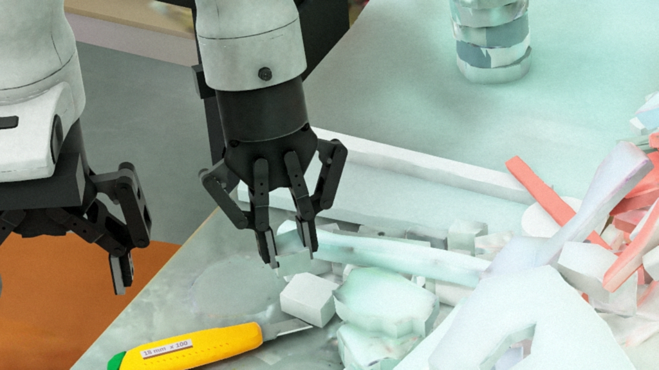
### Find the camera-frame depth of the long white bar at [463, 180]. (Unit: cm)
183

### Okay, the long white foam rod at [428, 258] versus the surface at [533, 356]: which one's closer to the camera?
surface at [533, 356]

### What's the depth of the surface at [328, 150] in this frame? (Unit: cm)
159

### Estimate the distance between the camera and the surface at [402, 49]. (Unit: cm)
206

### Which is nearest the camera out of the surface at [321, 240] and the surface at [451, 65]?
surface at [321, 240]

